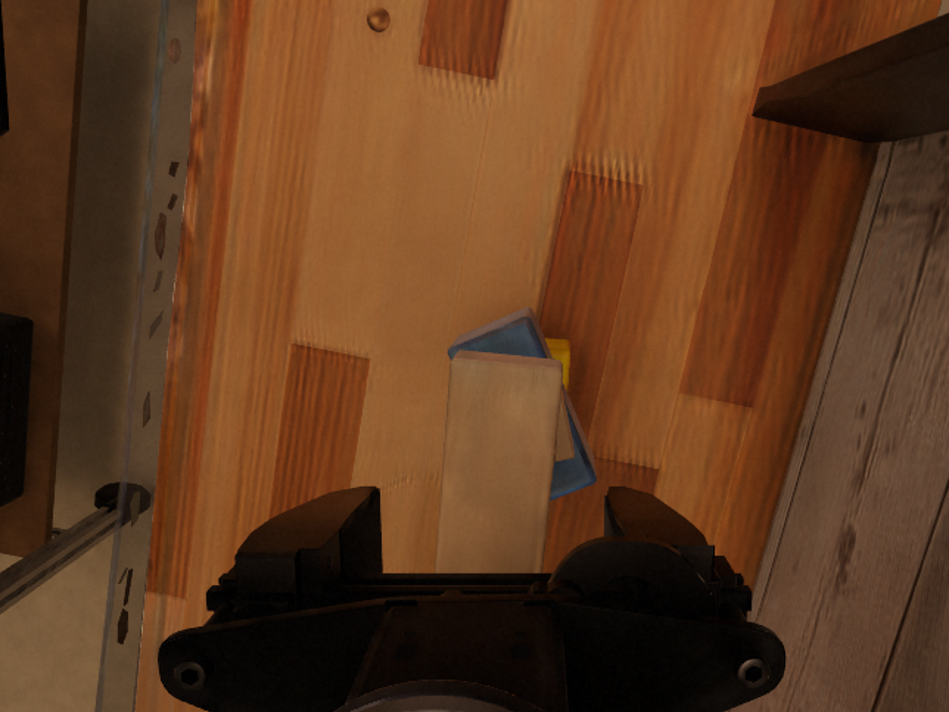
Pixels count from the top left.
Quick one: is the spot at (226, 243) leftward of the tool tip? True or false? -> true
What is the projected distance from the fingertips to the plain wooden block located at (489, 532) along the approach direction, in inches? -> Still 1.0 in.
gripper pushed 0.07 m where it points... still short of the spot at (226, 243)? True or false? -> true
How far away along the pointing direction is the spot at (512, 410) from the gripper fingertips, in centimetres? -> Estimated 2.3 cm.
